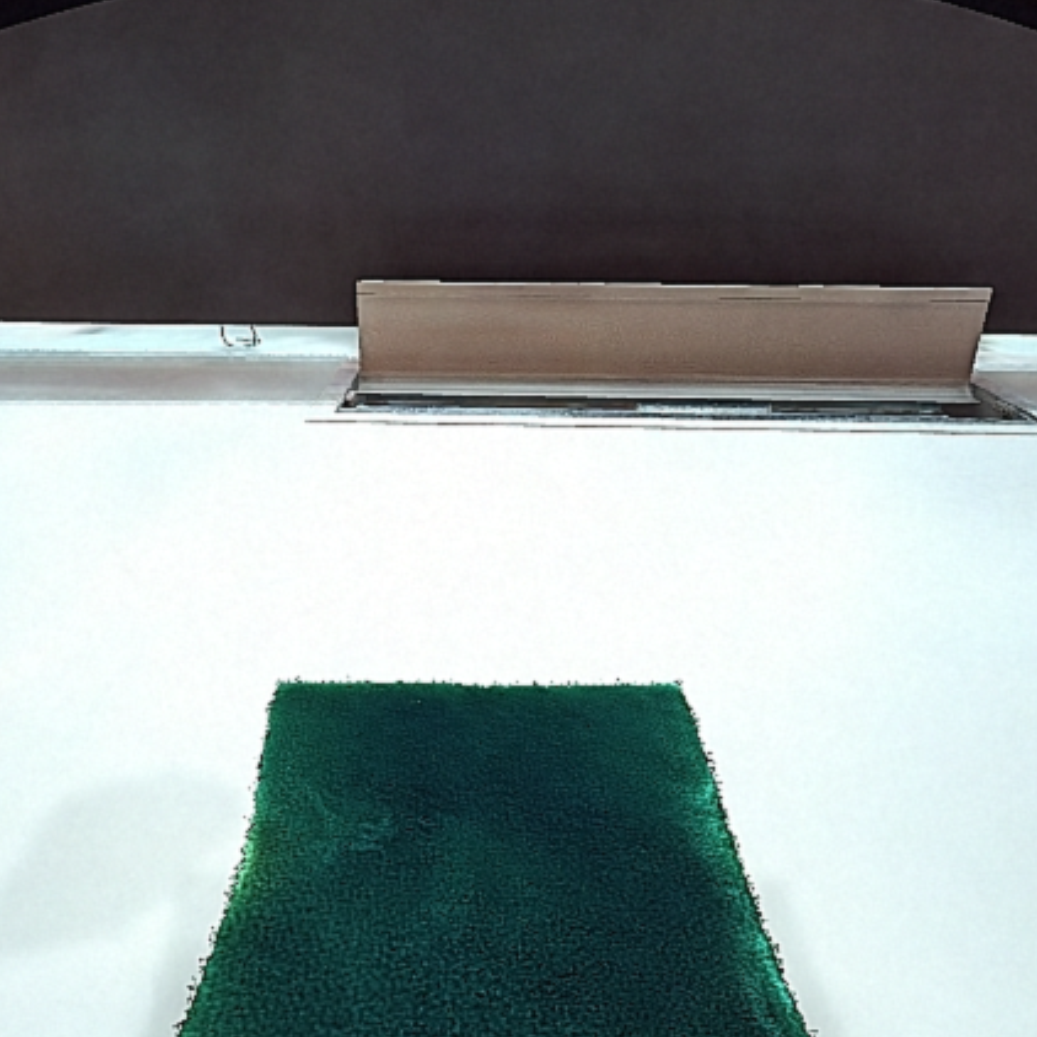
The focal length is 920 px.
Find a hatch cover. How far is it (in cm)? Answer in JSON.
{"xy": [797, 352], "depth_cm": 55.2}
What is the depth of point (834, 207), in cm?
54.6
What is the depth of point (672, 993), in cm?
10.0
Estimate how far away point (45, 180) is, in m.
0.553
